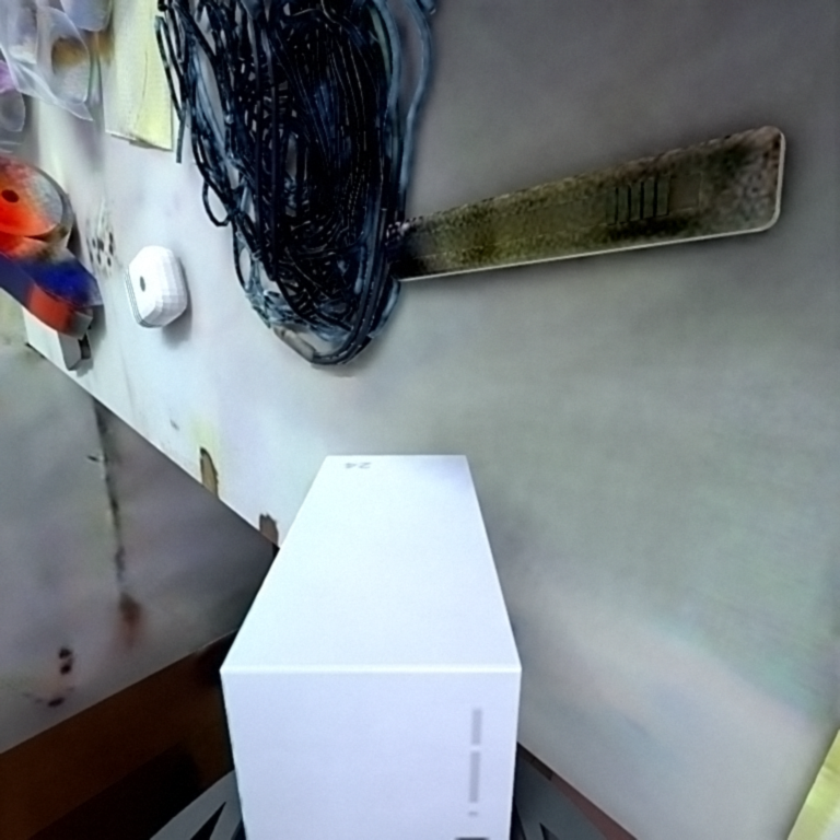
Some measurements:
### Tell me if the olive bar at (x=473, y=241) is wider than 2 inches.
No

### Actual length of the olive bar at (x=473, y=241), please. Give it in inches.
4.5 inches, roughly.

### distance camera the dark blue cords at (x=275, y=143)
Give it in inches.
Its depth is about 7.7 inches.

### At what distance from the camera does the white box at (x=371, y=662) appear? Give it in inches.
About 2.8 inches from the camera.

